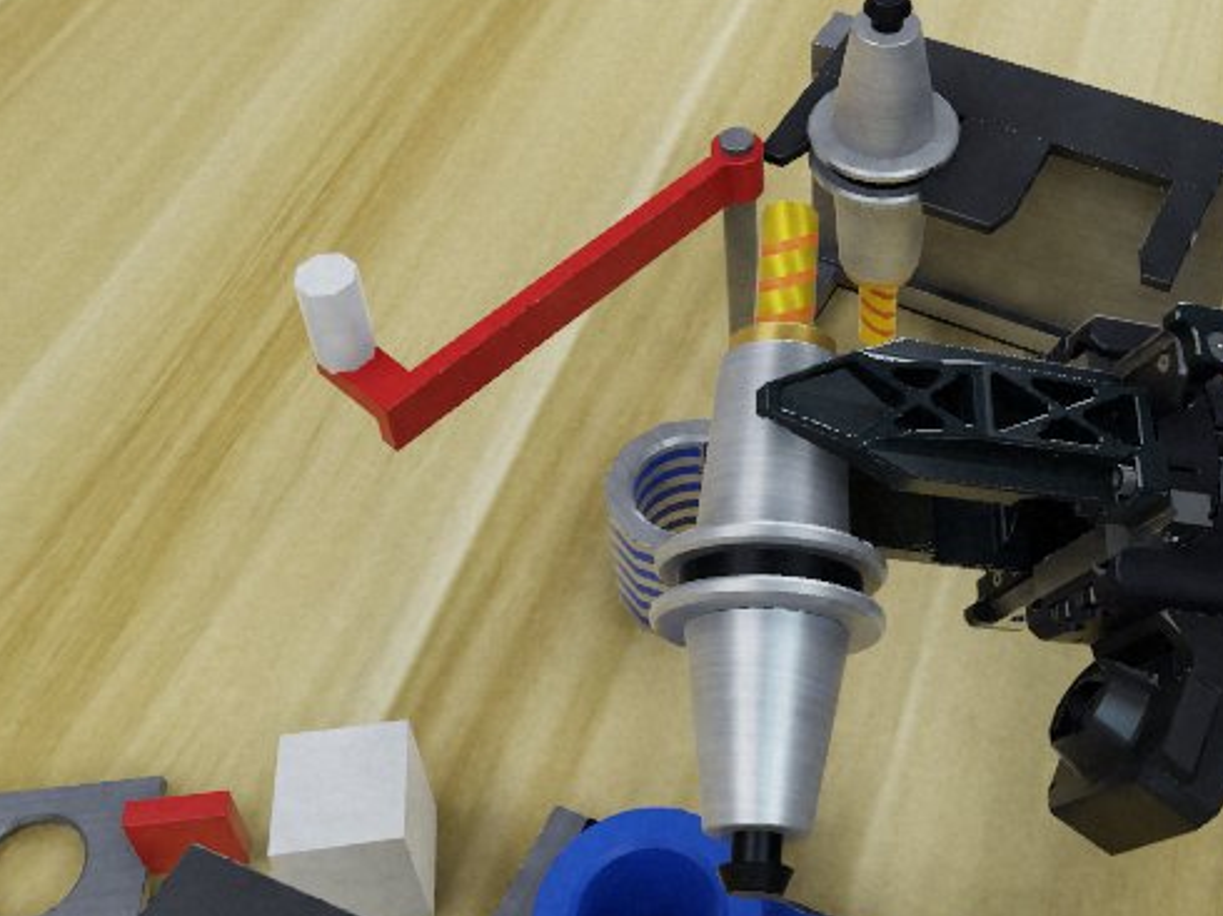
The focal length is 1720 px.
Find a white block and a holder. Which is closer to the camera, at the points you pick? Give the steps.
White block: at (330, 842), depth: about 40.1 cm
Holder: at (750, 667), depth: about 30.3 cm
Comparison: 30.3 < 40.1
Closer: holder
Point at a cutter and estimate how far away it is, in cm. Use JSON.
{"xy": [782, 233], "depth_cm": 35.6}
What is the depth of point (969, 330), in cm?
58.0
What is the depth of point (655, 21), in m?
0.70
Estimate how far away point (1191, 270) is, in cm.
52.5
